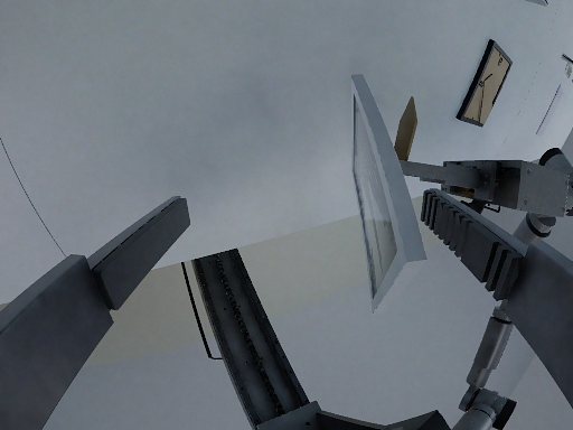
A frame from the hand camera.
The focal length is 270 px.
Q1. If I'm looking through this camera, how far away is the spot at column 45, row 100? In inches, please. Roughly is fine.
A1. Somewhere near 7 inches.

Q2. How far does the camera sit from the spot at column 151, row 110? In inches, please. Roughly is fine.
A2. Looks like 9 inches.

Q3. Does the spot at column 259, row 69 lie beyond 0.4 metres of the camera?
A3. No.

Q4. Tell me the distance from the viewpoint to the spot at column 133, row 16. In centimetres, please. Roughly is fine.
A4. I'd estimate 16 centimetres.

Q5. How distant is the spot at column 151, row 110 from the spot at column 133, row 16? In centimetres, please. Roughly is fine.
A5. 10 centimetres

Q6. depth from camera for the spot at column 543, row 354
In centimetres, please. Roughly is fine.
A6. Depth: 3 centimetres.

